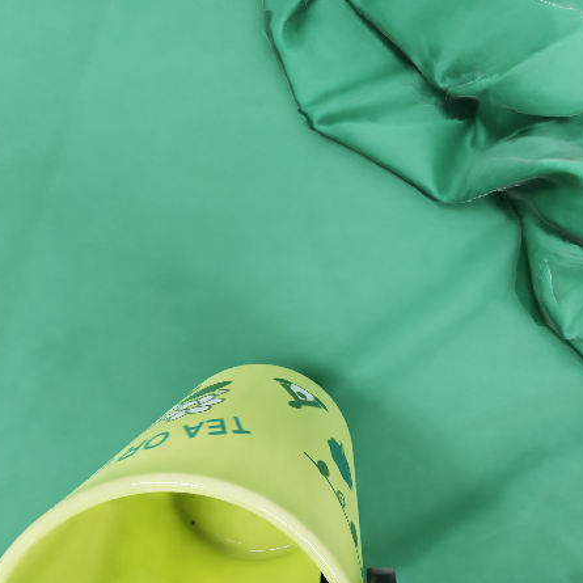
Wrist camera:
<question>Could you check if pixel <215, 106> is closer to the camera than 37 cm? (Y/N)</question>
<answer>Y</answer>
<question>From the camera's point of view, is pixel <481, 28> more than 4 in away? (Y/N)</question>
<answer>Y</answer>
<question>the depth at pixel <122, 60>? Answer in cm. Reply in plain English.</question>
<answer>Pixel <122, 60> sits 21.7 cm from the camera.</answer>
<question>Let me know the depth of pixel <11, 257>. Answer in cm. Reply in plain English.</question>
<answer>Pixel <11, 257> has a depth from the camera of 23.8 cm.</answer>
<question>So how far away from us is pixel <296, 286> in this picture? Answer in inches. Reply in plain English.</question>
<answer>Along the camera's viewing axis, pixel <296, 286> is 8.6 in out.</answer>
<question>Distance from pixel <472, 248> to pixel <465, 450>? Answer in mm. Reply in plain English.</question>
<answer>The actual distance between pixel <465, 450> and pixel <472, 248> is close to 109 mm.</answer>
